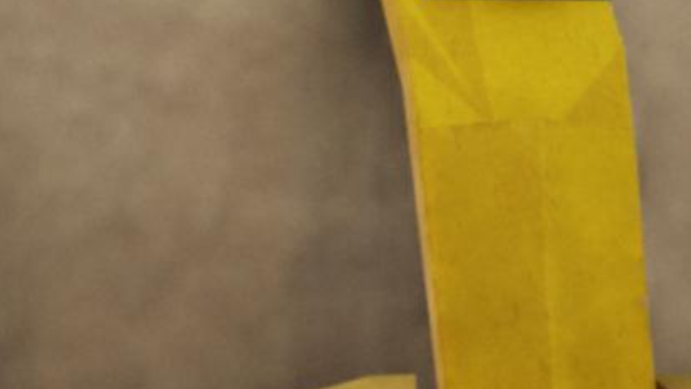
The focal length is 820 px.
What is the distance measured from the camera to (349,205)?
123mm

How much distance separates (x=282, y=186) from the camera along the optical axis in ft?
0.408

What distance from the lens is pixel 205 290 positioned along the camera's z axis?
116 mm

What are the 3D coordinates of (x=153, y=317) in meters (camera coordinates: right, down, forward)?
(-0.025, 0.016, 0.114)

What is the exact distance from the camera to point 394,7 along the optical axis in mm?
96

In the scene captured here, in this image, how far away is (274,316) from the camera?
115 millimetres

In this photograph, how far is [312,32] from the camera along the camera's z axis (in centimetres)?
13.7

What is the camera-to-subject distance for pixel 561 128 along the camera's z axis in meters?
0.081

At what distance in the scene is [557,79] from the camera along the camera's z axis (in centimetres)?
8.7

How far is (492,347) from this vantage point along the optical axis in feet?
0.238

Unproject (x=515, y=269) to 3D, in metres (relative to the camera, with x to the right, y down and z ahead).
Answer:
(0.016, 0.007, 0.075)

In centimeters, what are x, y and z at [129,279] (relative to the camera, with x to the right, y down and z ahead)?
(-2.9, 1.1, 11.6)
